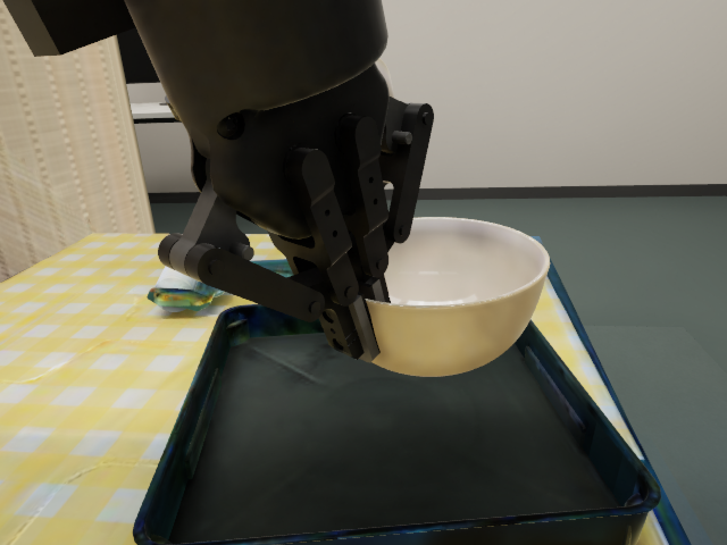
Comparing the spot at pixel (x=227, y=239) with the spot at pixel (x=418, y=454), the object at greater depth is the spot at pixel (x=418, y=454).
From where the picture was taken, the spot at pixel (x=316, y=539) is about 26.3 cm away.
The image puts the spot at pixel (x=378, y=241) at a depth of 22.0 cm.
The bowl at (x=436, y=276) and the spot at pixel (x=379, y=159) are 11.5 cm apart.
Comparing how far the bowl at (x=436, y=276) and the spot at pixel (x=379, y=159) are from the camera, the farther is the bowl at (x=436, y=276).
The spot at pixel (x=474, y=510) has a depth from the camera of 31.7 cm.
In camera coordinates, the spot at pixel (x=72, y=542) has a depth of 31.3 cm.
